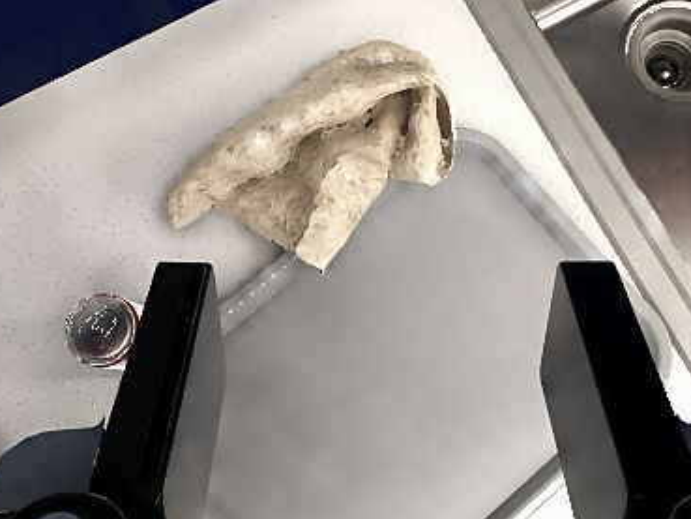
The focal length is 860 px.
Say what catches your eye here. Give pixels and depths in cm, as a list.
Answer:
- beige cloth (293, 184): 76.5 cm

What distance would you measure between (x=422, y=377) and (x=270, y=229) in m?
0.18

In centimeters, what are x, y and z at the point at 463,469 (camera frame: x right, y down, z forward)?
(10.1, 17.9, 74.2)

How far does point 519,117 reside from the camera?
794 millimetres

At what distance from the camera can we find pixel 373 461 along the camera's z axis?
0.74m

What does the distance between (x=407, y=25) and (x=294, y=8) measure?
10.9cm

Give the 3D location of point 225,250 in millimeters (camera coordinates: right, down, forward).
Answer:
(-108, -9, 778)

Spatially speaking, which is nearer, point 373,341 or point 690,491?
point 690,491

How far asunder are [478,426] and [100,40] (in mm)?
651

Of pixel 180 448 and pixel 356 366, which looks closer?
pixel 180 448

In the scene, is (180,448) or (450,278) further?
(450,278)

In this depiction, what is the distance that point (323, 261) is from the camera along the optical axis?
72.9cm

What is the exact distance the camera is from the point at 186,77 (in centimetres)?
80.5

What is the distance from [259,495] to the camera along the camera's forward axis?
0.74 meters

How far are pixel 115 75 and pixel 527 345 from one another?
45.4 centimetres

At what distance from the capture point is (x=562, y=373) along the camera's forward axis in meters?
0.11

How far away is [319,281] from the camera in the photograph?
769mm

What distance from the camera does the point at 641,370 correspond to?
9.5 cm
